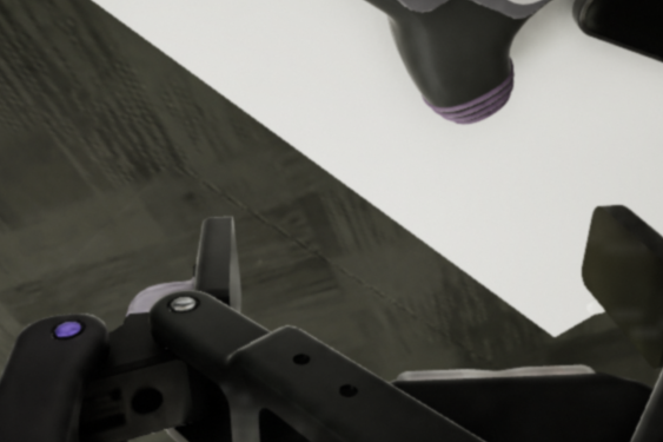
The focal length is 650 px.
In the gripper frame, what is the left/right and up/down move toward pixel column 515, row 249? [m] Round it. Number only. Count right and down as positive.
[0.09, 0.08]

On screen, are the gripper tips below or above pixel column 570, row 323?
above

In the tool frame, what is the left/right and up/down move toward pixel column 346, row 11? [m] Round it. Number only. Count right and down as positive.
[-0.01, -0.04]

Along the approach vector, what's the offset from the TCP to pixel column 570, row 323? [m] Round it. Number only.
0.16

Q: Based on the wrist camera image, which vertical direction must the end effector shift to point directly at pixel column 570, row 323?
down

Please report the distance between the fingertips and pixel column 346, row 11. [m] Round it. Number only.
0.11

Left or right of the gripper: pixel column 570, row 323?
right

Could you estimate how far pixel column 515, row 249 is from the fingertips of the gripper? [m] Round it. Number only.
0.19

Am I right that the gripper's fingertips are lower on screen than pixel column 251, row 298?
no

